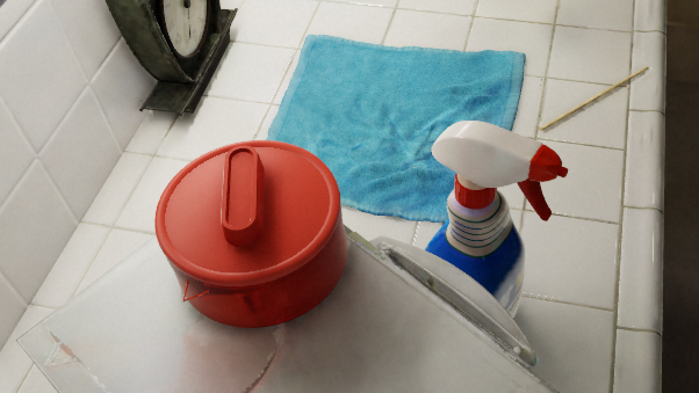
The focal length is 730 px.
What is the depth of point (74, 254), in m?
0.788
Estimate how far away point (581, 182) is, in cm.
81.6
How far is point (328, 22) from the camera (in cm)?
101.1
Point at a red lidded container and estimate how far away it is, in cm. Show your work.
Location: (236, 219)
Opposite edges: (158, 243), (337, 183)
Span in the image = √((337 - 158)² + (243 - 183)²) = 189 px
Real span ≈ 12.2 cm
Depth = focal length · real span / span in the image = 730 · 12.2 / 189 = 47.1 cm
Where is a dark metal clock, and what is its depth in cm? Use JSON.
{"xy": [165, 17], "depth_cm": 82.5}
